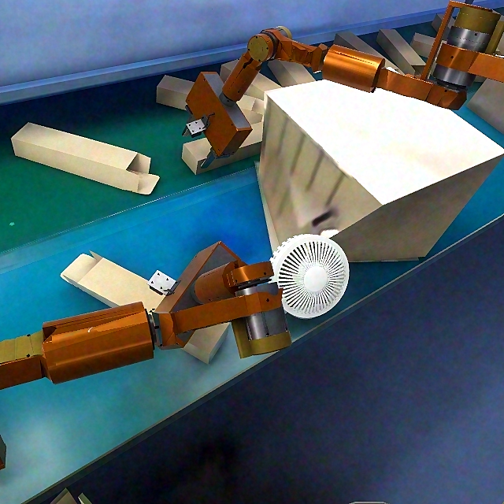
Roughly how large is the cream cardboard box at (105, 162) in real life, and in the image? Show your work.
True size: about 32.1 cm
Edge pixels: (15, 134), (158, 179)
Apparent size = sqrt((158 - 15)^2 + (179 - 134)^2) = 150 px
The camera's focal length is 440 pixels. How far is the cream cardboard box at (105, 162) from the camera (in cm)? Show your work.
Distance = focal length * true size / apparent size = 440 * 32.1 / 150 = 94.2 cm
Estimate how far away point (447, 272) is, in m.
2.05
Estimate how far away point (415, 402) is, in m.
1.61
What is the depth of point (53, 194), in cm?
92.4
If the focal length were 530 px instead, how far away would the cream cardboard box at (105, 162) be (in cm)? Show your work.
Distance = focal length * true size / apparent size = 530 * 32.1 / 150 = 113.4 cm
